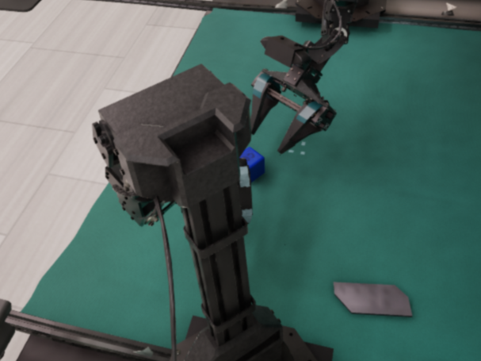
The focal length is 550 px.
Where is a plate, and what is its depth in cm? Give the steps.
Position in the image: (391, 298)
Edges: (336, 297), (409, 301)
Apparent size = √((409 − 336)² + (301 − 297)²) = 73 px
True size ≈ 9.8 cm
Distance from the camera = focal length × true size / apparent size = 550 × 9.8 / 73 = 73.8 cm
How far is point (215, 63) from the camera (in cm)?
121.5
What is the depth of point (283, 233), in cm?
86.9
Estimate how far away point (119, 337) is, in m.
0.750
